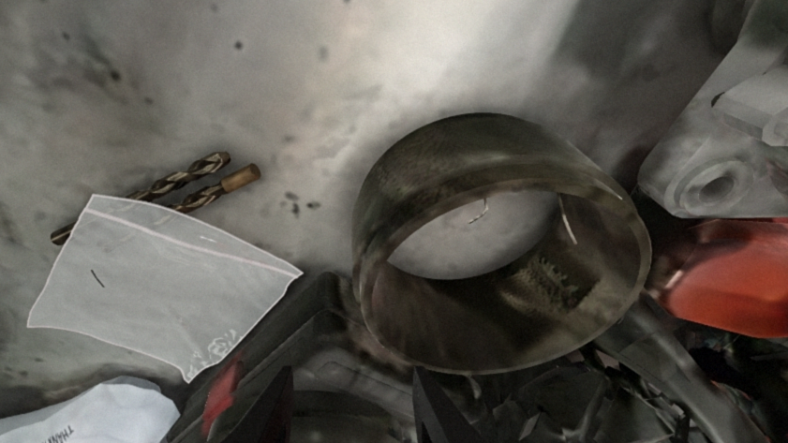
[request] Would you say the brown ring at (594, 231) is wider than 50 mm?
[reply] yep
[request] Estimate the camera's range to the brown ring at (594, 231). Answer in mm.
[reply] Roughly 157 mm from the viewpoint.
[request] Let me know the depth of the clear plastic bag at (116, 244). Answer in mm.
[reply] 181 mm from the camera.
